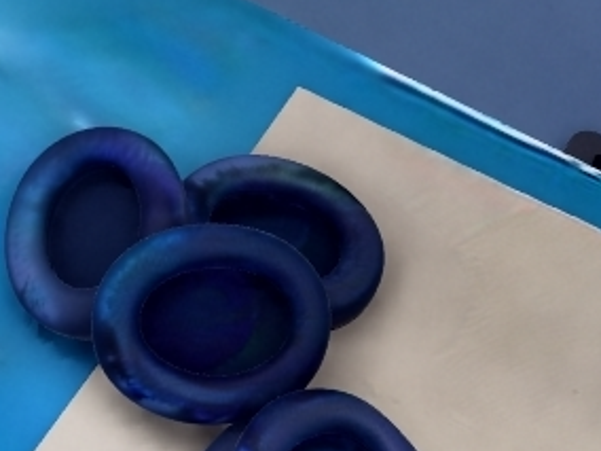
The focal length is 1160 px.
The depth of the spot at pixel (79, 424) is 49.1 cm.
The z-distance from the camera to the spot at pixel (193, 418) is 46.7 cm.
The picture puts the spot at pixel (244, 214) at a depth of 54.0 cm.
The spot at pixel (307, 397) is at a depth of 46.0 cm.
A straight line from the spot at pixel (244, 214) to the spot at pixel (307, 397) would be 11.2 cm long.
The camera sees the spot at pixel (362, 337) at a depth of 52.0 cm.
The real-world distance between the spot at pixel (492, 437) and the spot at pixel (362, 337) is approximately 7.2 cm.
